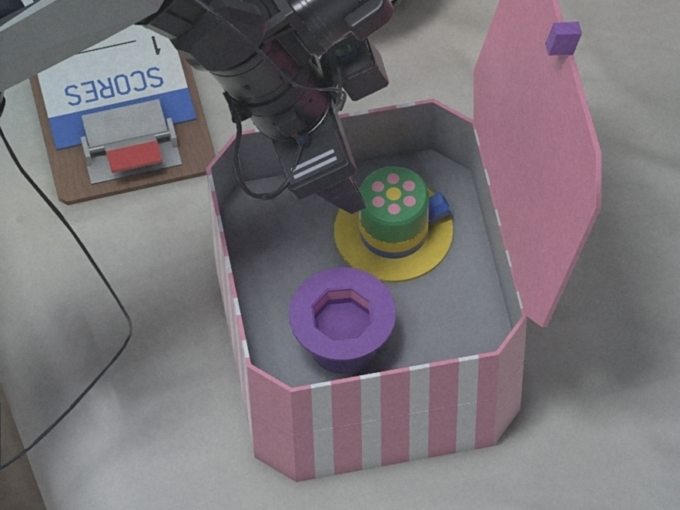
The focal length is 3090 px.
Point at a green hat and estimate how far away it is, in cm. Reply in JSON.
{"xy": [393, 216], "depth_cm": 222.8}
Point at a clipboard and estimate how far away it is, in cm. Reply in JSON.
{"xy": [152, 146], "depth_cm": 237.1}
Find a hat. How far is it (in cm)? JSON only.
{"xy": [363, 310], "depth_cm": 221.7}
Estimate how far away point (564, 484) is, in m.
2.256
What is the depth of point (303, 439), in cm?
220.1
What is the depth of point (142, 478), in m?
2.258
